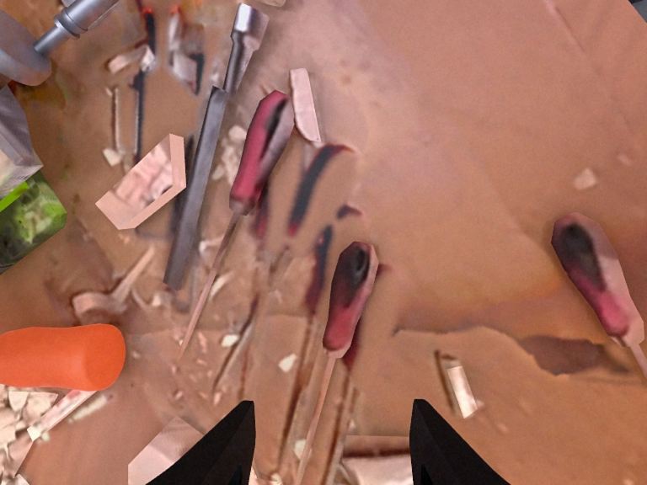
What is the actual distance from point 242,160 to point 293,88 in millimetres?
42

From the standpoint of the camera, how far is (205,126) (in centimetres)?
19.3

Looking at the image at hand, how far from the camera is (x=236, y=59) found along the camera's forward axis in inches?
7.32

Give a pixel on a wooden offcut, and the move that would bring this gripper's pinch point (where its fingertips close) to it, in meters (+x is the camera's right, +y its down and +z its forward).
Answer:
[125,210], offset (-0.101, -0.063, 0.095)

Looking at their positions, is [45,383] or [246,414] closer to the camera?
[246,414]

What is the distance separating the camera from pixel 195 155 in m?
0.20

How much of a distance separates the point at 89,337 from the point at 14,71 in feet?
0.40

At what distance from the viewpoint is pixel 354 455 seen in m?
0.19

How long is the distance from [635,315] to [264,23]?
20.5cm

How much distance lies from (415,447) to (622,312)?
0.420 feet

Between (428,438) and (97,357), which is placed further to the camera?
(97,357)

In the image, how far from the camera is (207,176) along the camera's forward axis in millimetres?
200

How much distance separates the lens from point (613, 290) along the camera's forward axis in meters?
0.17

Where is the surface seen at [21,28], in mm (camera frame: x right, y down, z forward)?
(-137, -97, 183)

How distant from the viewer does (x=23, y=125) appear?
0.19 meters

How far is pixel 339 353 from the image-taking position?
0.654 ft

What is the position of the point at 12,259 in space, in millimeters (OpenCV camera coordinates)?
(-172, 10, 223)

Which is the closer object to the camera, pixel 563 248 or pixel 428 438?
pixel 428 438
